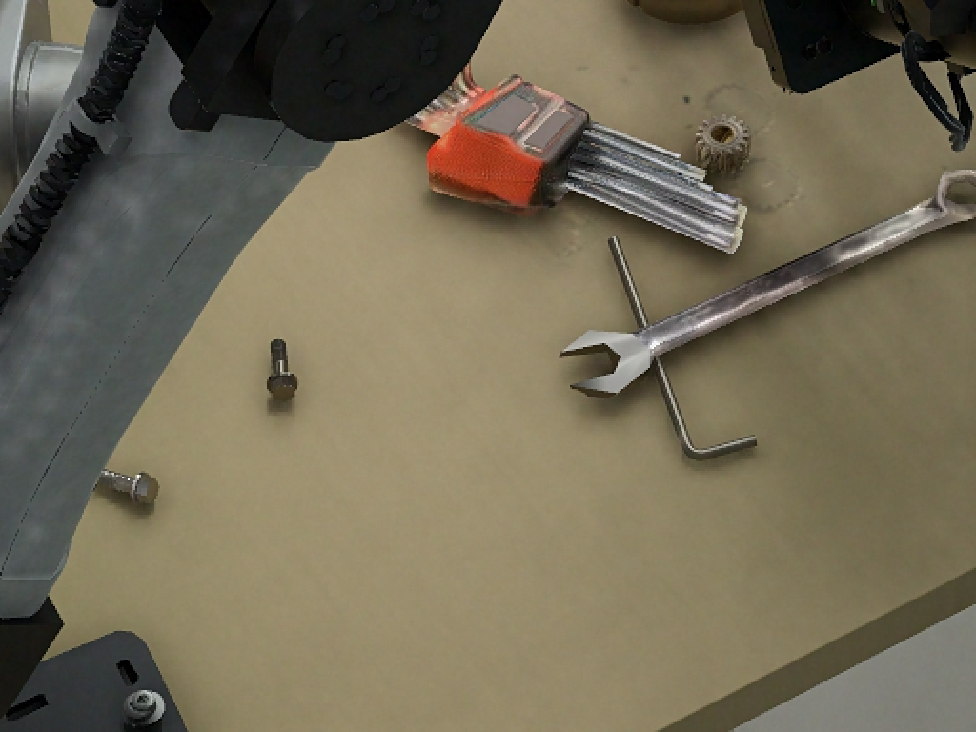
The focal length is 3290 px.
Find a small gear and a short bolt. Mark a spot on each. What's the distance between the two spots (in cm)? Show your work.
Small gear: at (727, 143), depth ~ 123.0 cm
Short bolt: at (147, 494), depth ~ 115.1 cm
Difference across the image ~ 24.4 cm
Depth difference = 123.0 - 115.1 = 7.9 cm
Total distance = sqrt(difference across the image**2 + depth difference**2) = sqrt(24.4**2 + 7.9**2) = 25.6 cm
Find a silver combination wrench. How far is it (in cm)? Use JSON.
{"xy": [631, 359], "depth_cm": 117.4}
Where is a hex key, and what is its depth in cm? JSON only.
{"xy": [731, 447], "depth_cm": 115.6}
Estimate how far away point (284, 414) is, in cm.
118.0
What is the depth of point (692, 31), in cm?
127.9
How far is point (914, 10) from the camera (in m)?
1.026
